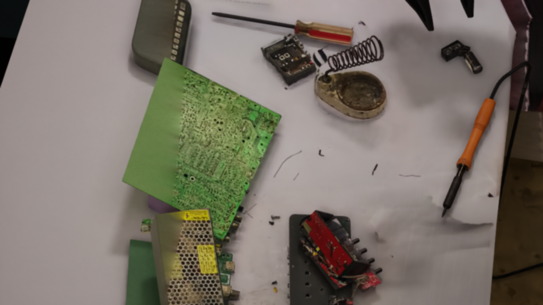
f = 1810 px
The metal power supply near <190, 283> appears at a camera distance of 2.31 m.
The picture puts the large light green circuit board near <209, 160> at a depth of 2.47 m.
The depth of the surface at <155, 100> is 2.50 m.
